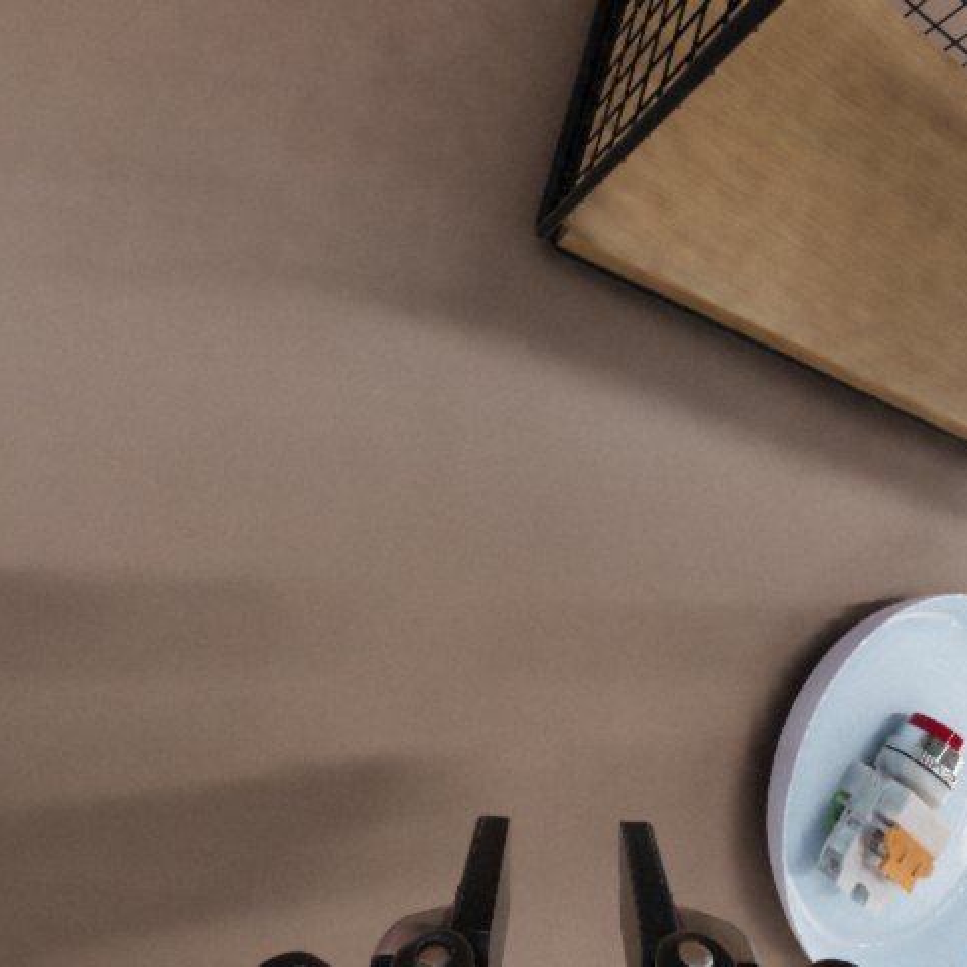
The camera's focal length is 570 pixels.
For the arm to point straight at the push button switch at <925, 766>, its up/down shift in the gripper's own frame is 3.1 cm down.
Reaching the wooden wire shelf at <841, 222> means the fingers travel 11.1 cm right, 19.6 cm up and 9.6 cm forward.
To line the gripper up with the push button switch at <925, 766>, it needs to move 15.5 cm right.
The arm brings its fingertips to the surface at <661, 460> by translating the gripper 3.8 cm right, 9.9 cm up and 9.5 cm forward.
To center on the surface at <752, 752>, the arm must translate right.
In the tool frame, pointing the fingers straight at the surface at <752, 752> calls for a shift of 8.1 cm right and 2.6 cm down.
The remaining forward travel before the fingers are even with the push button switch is 12.0 cm.
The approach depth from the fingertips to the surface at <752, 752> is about 12.2 cm.
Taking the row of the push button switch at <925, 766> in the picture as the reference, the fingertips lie below it.
